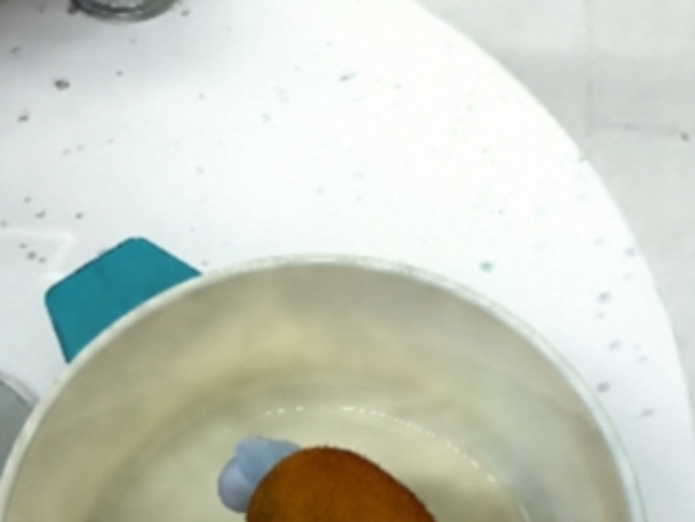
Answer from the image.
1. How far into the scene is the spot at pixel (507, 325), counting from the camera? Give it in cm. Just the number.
21.9
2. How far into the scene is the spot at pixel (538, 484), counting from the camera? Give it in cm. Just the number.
24.6
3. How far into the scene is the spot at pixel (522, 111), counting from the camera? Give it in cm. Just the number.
33.2
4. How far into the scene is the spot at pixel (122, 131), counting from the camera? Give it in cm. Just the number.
32.5
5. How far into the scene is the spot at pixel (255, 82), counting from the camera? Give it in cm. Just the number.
33.8
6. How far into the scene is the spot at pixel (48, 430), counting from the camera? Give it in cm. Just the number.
20.8
